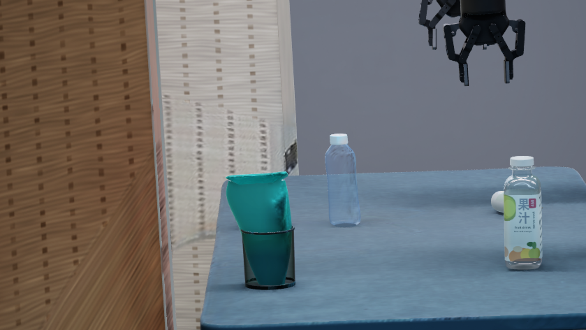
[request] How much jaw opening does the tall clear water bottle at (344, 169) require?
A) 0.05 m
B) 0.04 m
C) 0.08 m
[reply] A
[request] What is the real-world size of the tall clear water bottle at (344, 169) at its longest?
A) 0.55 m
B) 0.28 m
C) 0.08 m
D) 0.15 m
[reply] D
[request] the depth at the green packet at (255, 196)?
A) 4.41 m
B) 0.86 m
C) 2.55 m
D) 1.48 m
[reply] A
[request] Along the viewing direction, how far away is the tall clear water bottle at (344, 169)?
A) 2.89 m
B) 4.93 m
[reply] B
